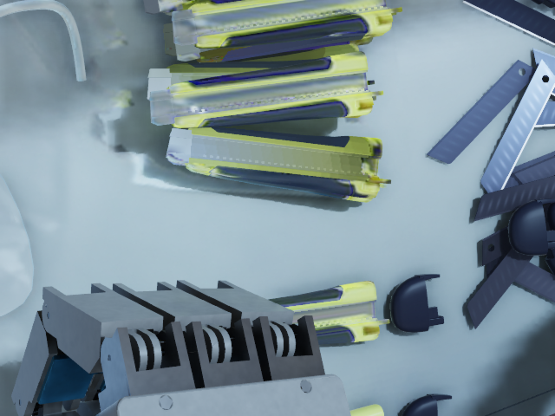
Tell me the distance from the viewpoint to the loose end cap @ (414, 317). Use mm. Number only.
Answer: 608
Tell me the distance from the viewpoint to the loose blade @ (502, 154). Use mm. Number only.
Answer: 636
Tell me the distance from the viewpoint to pixel (140, 311). Use mm. Number only.
Answer: 369
Tell me the distance from the viewpoint to pixel (362, 321). Use mm. Number only.
Answer: 594
Tell me the distance from the viewpoint to pixel (509, 89). Use mm. Number only.
Answer: 639
Tell me the distance from the viewpoint to pixel (42, 353). Use mm. Number only.
Answer: 400
Which sits further from the lens, pixel (270, 412) or pixel (484, 180)?
Answer: pixel (484, 180)
Distance of pixel (247, 135) from camera < 200 mm? Write 1 for yes and 0 for no.
Answer: 0
